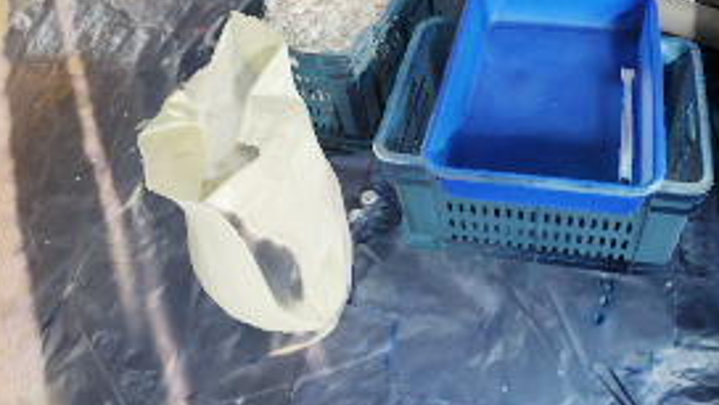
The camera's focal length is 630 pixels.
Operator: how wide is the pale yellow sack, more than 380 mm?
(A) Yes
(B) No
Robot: (B)
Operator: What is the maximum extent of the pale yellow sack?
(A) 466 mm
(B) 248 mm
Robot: (A)
